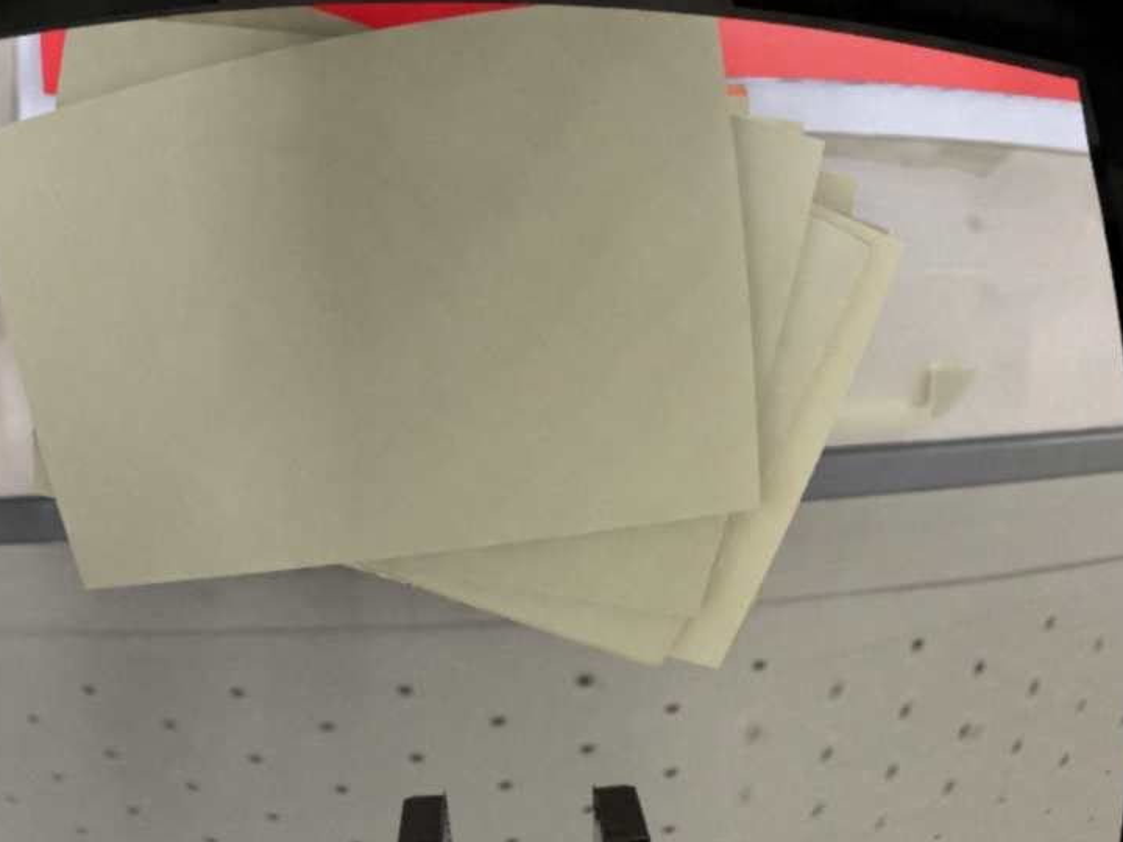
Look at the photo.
width of the beige panel seen at column 281, row 329 (millimeters): 158
the beige panel seen at column 281, row 329 camera depth (millimeters): 248
